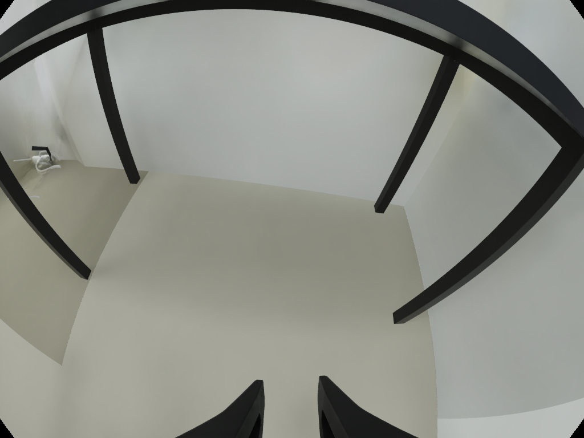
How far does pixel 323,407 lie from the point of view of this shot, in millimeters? about 65 millimeters
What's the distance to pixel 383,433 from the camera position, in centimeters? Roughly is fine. about 4 centimeters
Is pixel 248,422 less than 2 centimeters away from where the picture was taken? no
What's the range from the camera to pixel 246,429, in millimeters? about 50 millimeters
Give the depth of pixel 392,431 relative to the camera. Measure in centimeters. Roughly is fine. about 4 centimeters
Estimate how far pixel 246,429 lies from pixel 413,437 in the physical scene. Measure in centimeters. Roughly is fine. about 4 centimeters
